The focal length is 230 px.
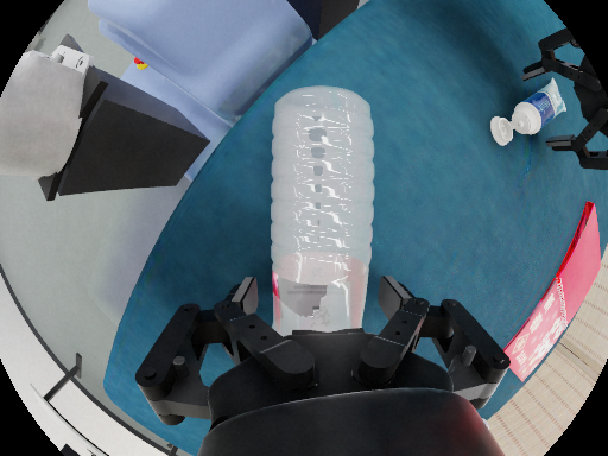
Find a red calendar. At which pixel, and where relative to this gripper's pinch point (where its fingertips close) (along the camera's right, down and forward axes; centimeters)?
[546, 314], offset (38.0, 9.7, 3.8)

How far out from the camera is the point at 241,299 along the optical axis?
0.377 ft

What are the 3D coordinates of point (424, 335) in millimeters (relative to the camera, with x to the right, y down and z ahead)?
(65, 58, 102)

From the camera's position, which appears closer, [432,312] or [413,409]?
[413,409]

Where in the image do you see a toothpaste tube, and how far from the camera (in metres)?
[532,119], 0.121 metres

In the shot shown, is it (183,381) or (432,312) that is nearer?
(183,381)

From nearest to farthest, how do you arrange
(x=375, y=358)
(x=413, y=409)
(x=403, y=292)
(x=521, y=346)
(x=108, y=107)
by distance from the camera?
(x=413, y=409) → (x=375, y=358) → (x=403, y=292) → (x=108, y=107) → (x=521, y=346)

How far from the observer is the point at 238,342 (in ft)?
0.275

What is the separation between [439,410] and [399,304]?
0.095 m

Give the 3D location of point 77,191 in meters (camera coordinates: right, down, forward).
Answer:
(-0.311, -0.050, 0.200)

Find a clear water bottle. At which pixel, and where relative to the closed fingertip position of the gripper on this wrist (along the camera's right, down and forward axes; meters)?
[310, 253], offset (-0.007, -0.029, -0.041)

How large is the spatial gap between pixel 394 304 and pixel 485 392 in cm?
7.4

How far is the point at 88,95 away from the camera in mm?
135

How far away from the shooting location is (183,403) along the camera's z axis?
0.051m

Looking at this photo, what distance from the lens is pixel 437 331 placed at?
99mm

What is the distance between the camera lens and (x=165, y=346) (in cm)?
6.9

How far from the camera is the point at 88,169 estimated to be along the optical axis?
19.7 cm

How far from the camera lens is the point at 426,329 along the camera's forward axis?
0.330 feet

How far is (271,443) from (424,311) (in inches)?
3.84
